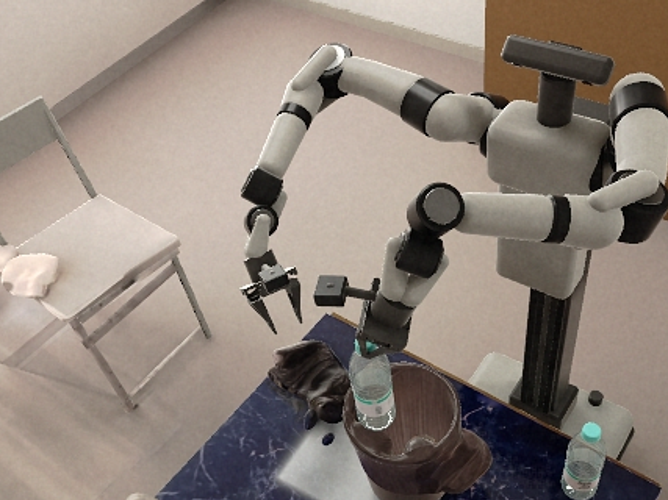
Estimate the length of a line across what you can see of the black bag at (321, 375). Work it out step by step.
Real size ≈ 12.5 cm
Opposite edges: (295, 395), (340, 362)
Size in pixels = √((340 − 295)² + (395 − 362)²) = 56 px
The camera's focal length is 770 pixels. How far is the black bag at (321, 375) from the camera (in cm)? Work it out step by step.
Depth = focal length × real size ÷ size in pixels = 770 × 12.5 ÷ 56 = 171.9 cm
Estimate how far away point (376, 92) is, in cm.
139.0
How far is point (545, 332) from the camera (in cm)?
187.8
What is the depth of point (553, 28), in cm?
264.9
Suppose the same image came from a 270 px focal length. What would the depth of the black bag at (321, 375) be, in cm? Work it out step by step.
Depth = focal length × real size ÷ size in pixels = 270 × 12.5 ÷ 56 = 60.3 cm
